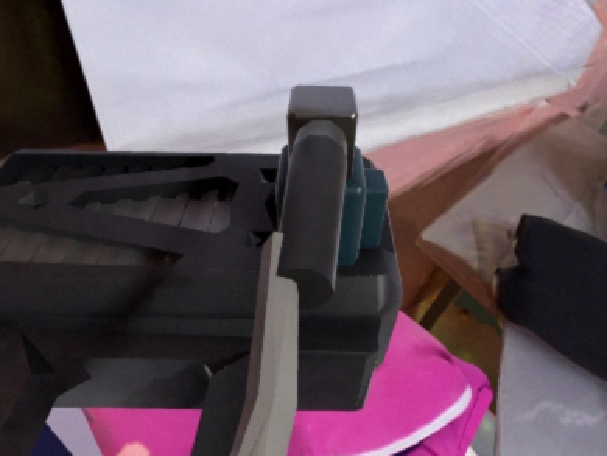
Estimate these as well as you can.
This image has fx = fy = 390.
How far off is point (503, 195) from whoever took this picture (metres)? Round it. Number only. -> 0.56
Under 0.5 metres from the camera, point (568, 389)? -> yes
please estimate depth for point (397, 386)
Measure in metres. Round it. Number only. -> 0.21
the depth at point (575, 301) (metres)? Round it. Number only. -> 0.39
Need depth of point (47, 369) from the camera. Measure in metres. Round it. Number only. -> 0.05
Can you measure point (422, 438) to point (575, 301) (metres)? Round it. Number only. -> 0.30
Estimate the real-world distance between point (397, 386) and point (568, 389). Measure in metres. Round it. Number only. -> 0.26
